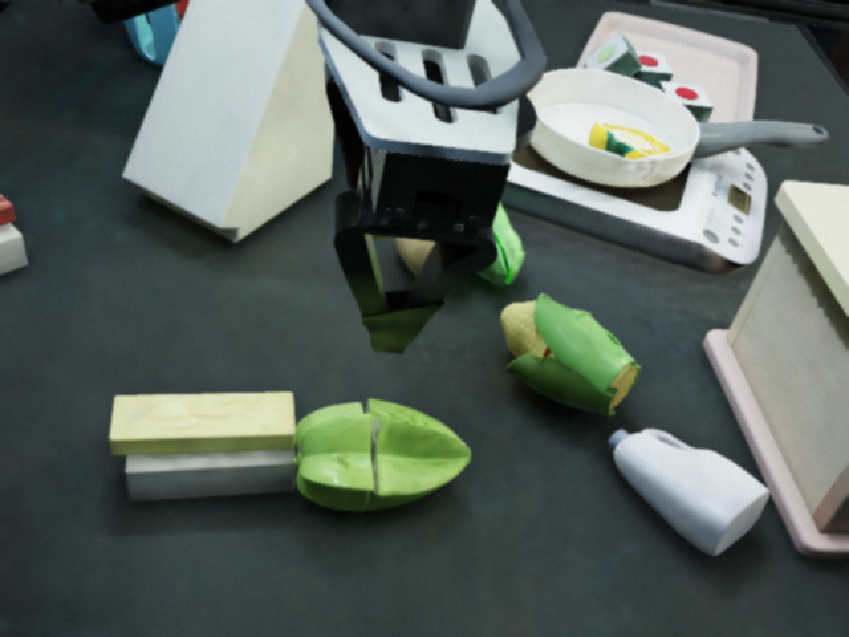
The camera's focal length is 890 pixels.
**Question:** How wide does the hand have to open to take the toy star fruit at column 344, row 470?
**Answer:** 35 mm

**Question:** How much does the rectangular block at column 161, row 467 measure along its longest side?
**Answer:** 70 mm

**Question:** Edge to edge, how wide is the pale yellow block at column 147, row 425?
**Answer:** 26 mm

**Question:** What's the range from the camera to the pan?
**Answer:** 545 mm

